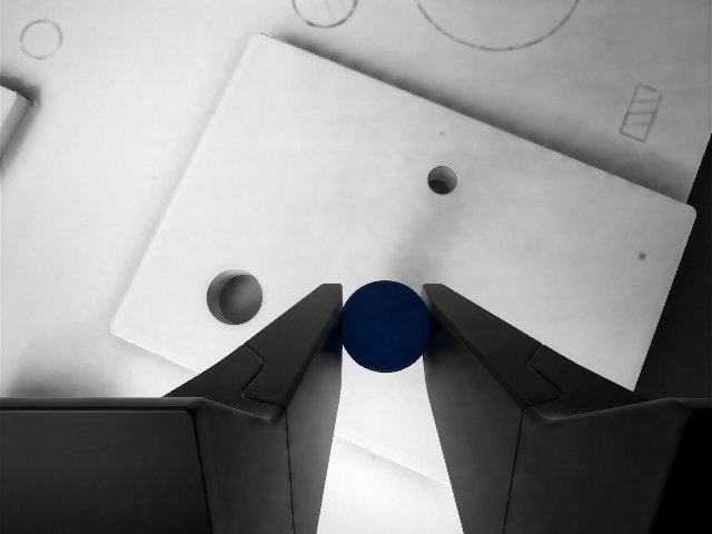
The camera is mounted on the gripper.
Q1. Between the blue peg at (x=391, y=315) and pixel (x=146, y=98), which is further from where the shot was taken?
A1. pixel (x=146, y=98)

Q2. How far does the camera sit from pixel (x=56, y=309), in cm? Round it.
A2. 17 cm

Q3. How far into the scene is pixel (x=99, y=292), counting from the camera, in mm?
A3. 174 mm

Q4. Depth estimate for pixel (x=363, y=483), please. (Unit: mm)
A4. 165 mm

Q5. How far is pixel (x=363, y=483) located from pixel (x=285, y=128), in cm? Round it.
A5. 11 cm

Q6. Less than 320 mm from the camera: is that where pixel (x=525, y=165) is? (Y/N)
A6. Y

